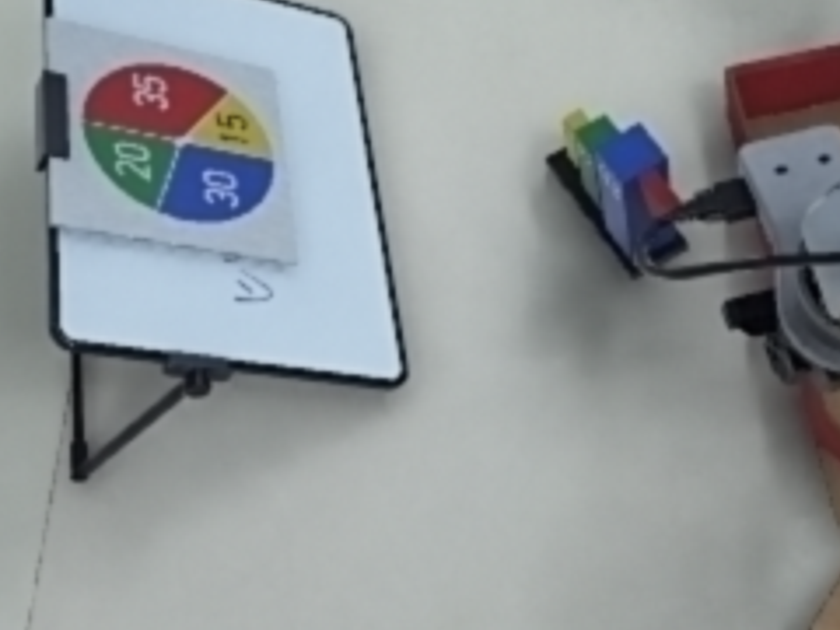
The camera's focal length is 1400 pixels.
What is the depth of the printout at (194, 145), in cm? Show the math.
Real size ≈ 14.9 cm
Edge pixels: (35, 119), (286, 161)
Size in pixels = sqrt((286 - 35)^2 + (161 - 119)^2) = 254 px
Distance = focal length * real size / size in pixels = 1400 * 14.9 / 254 = 82.1 cm
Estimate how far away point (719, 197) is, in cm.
63.2
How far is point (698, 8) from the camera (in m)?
0.926
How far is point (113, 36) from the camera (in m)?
0.832
